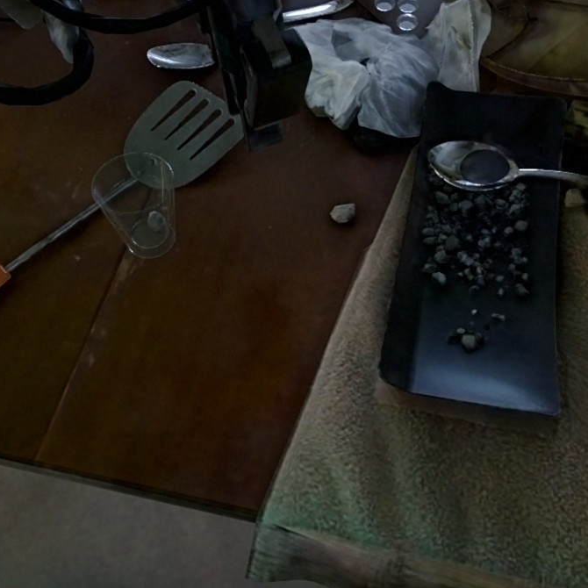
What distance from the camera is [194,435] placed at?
0.41 meters

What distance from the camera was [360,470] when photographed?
0.40 metres

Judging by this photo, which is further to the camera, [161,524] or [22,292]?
[161,524]

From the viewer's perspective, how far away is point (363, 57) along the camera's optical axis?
563 millimetres

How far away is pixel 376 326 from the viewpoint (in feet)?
1.47

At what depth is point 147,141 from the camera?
519mm

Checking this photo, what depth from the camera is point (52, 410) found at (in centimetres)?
42.2

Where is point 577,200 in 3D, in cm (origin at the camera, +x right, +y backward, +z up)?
(20.0, -48.1, 6.6)

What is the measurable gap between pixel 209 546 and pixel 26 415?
766 millimetres

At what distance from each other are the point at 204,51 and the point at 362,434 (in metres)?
0.38

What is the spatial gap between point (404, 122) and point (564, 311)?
0.611ft

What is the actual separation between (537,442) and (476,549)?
7.4 centimetres

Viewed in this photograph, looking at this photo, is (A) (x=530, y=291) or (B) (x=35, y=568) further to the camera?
(B) (x=35, y=568)

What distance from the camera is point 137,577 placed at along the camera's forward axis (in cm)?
108.4

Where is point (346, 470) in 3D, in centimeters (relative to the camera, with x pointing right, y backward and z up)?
(3.0, -39.6, -10.3)

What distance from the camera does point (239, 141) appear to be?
1.777ft

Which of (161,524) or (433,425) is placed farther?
(161,524)
